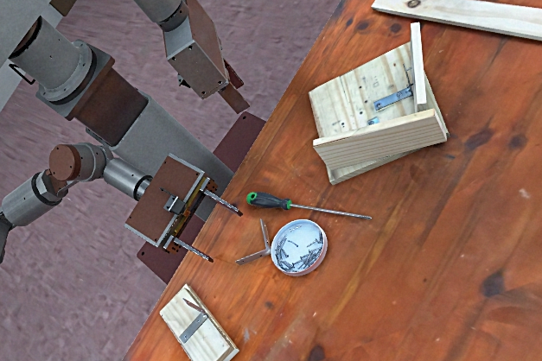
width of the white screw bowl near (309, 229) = 10 cm.
